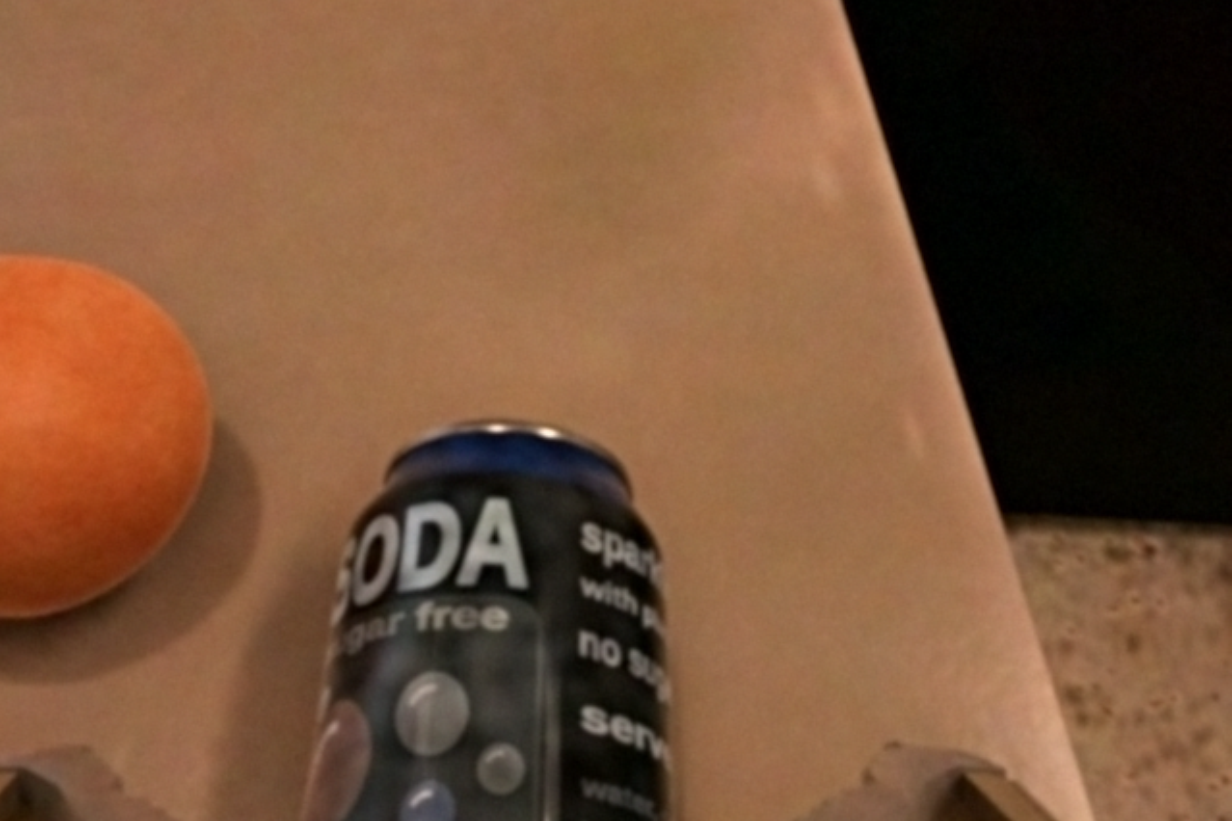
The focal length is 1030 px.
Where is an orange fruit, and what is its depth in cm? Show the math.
Pixel: (60, 392)
Opposite edges: (5, 256), (5, 616)
Size in the image = 616 - 256 = 360 px
Actual size ≈ 7.3 cm
Distance from the camera = focal length · actual size / size in the image = 1030 · 7.3 / 360 = 20.9 cm
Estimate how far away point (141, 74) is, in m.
0.379
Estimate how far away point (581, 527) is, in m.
0.187
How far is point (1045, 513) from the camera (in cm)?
117.1
